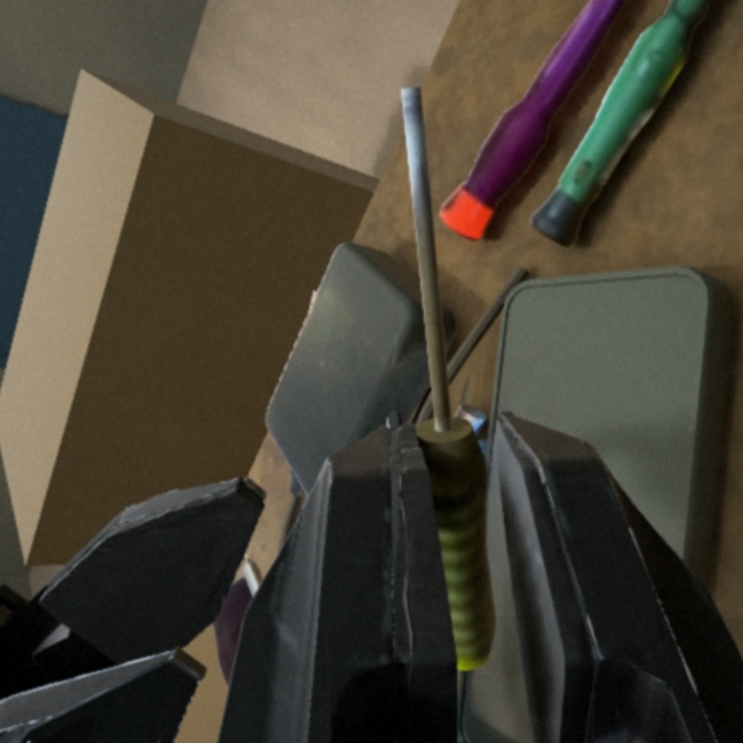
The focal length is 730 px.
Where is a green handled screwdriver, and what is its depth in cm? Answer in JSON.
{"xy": [644, 92], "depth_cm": 22.7}
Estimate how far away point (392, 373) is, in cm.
29.1
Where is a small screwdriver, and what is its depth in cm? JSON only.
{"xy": [450, 488], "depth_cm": 9.9}
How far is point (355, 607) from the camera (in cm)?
6.0
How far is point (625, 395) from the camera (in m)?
0.216
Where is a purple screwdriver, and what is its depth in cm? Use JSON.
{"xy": [499, 158], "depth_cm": 26.7}
